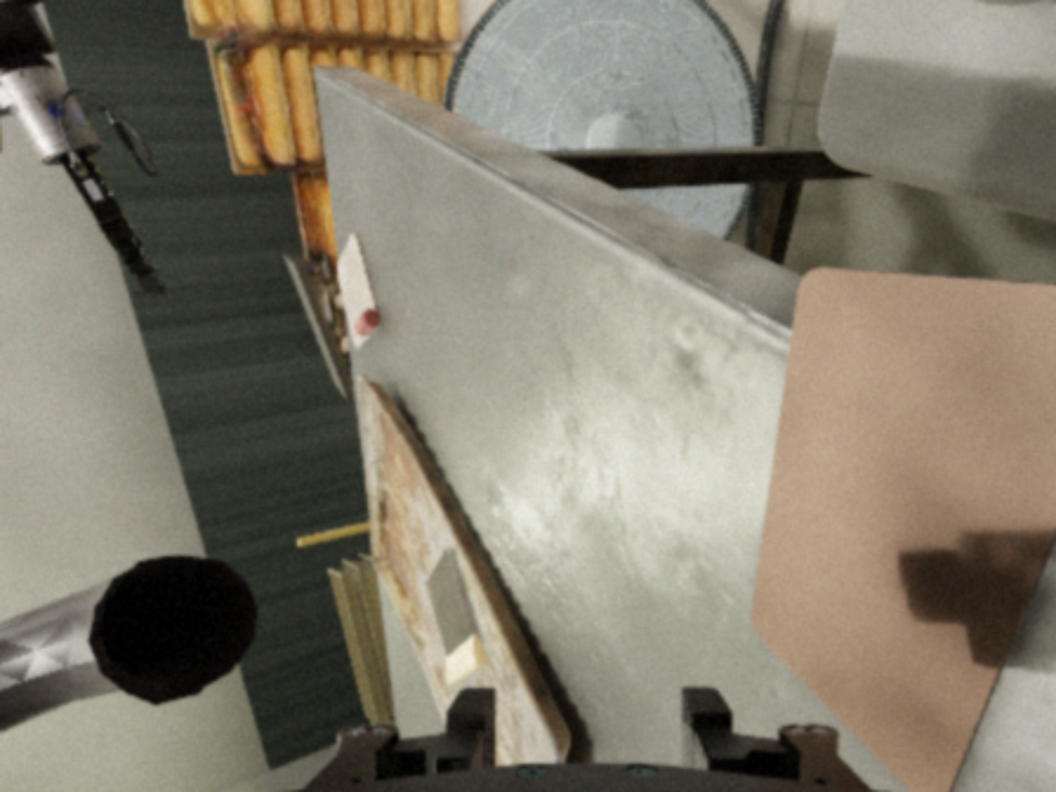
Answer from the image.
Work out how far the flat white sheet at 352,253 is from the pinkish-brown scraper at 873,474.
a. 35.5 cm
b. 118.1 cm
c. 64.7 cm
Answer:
c.
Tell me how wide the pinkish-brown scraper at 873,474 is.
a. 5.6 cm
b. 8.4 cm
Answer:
b.
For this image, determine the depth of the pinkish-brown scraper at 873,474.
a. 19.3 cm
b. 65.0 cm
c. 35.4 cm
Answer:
a.
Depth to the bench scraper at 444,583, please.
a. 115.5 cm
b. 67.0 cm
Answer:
b.
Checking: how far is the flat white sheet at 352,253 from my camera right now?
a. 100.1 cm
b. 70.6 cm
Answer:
b.
